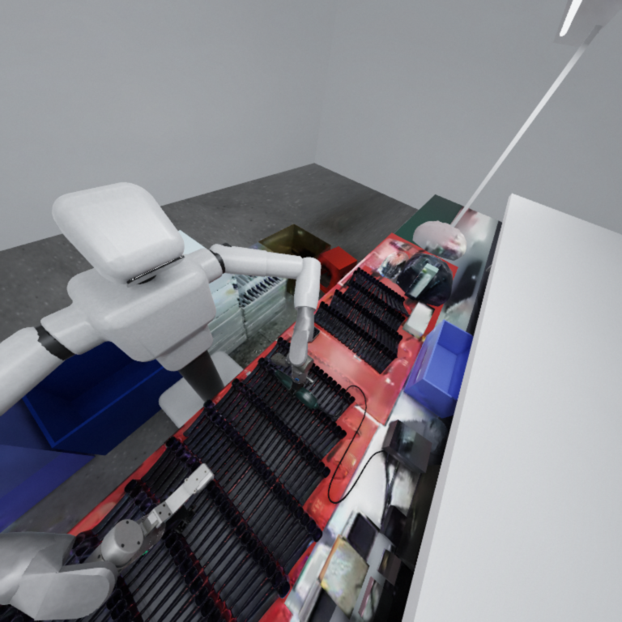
Could you estimate how far the spot at pixel (269, 368) is from the camera? No need to be exact.
Answer: approximately 1.00 m
Distance from the spot at pixel (269, 368) to the spot at pixel (15, 526)? No need to be exact.
Answer: approximately 1.55 m
I want the one farther from the camera, the spot at pixel (15, 526) or the spot at pixel (162, 220).
Answer: the spot at pixel (15, 526)
is the spot at pixel (16, 593) more distant from the lens than the spot at pixel (260, 435)
Answer: no
Which of the spot at pixel (566, 243) and the spot at pixel (109, 397) is the camera farther from?
Answer: the spot at pixel (109, 397)
